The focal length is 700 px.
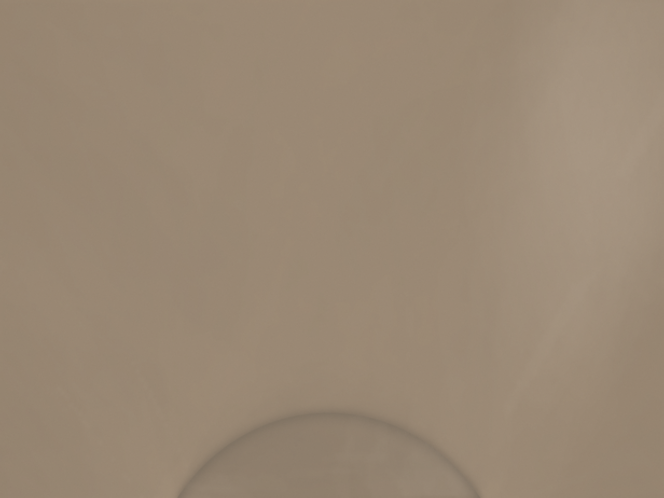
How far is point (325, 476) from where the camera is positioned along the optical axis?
10.7 cm

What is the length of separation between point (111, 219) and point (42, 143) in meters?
0.01

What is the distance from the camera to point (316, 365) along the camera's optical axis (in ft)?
0.34

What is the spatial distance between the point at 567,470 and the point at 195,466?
54mm

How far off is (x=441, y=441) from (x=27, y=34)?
8.1 cm

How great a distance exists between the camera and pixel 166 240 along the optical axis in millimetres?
77

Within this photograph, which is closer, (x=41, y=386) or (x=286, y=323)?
(x=41, y=386)

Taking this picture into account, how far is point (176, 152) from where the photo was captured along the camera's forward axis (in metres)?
0.07

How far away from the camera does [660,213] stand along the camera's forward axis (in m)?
0.06

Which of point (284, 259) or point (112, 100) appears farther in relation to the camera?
point (284, 259)

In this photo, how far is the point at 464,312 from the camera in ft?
0.29

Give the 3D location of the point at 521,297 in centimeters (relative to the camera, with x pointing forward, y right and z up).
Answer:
(8.0, 2.2, -0.6)

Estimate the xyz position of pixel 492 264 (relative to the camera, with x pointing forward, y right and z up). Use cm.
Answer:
(8.0, 1.8, -0.2)

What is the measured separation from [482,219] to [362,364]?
0.117ft

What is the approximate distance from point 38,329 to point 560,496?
0.06 metres

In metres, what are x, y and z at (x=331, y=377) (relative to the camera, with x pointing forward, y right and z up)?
(0.106, 0.000, -0.020)

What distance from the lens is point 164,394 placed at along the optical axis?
0.09 meters

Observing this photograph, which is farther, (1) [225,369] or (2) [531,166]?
(1) [225,369]

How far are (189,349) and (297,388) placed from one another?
0.02 m

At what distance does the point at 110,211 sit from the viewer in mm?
70

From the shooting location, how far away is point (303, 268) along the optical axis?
0.09 meters
